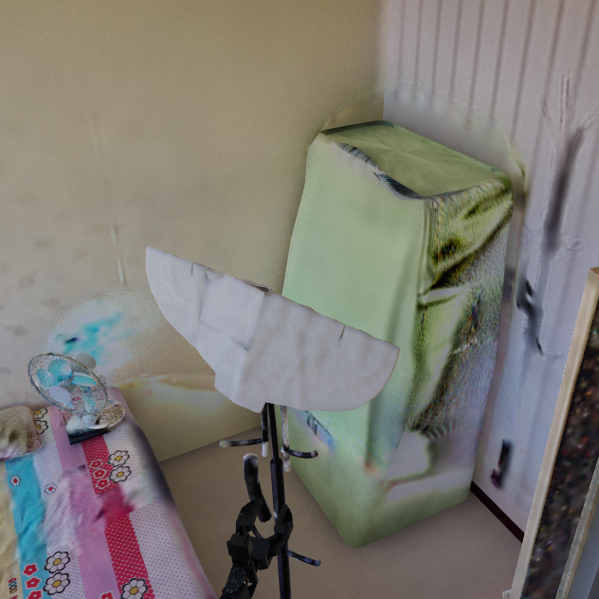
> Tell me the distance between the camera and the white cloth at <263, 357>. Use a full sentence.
The distance from the camera to the white cloth at <263, 357> is 4.7 ft.
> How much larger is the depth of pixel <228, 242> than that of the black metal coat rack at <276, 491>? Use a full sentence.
Along the optical axis, pixel <228, 242> is offset behind the black metal coat rack at <276, 491> by 4.4 ft.
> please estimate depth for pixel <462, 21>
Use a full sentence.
The photo places pixel <462, 21> at a depth of 8.0 ft.
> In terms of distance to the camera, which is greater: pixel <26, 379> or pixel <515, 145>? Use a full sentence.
Between pixel <26, 379> and pixel <515, 145>, the one lying at greater depth is pixel <26, 379>.
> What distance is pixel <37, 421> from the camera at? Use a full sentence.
From where the picture was taken, pixel <37, 421> is about 9.5 ft away.
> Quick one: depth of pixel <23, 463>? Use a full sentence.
Relative to the camera, pixel <23, 463> sits at a depth of 8.8 ft.
